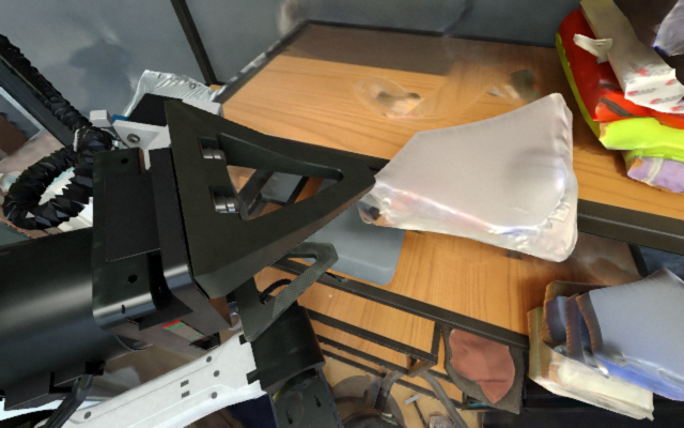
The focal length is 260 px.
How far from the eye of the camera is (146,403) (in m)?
0.25

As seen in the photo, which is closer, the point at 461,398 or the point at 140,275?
the point at 140,275

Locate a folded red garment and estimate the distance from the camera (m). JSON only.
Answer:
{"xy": [597, 85], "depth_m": 0.228}

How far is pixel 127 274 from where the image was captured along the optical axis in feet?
0.24

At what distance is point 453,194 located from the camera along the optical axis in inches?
7.22

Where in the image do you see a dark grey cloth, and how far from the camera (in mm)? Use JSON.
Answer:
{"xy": [463, 384], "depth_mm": 725}

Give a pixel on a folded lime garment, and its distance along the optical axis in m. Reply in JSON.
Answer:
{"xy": [644, 126], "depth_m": 0.210}

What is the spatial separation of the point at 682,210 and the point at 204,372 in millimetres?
436

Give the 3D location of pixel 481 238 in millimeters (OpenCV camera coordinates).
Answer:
(91, 16, 171)

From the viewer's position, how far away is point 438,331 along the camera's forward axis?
0.70 metres

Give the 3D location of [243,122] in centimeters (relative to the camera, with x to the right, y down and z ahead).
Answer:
(-10.9, -10.0, 28.7)

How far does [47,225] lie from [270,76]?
0.31 meters

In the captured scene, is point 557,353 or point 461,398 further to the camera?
point 461,398

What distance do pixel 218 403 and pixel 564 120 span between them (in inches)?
16.30

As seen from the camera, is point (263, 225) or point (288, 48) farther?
point (288, 48)

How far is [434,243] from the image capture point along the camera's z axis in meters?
0.53

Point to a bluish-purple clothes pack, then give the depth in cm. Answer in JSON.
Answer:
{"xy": [555, 310], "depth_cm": 37.3}

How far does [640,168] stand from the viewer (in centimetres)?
21.2

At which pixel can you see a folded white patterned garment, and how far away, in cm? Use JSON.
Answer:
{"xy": [653, 72], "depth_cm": 19.4}

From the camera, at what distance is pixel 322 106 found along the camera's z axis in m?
0.30

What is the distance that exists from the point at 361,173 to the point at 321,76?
0.28m

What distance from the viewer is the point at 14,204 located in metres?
0.10

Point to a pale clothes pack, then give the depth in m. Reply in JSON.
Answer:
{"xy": [439, 181], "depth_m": 0.190}
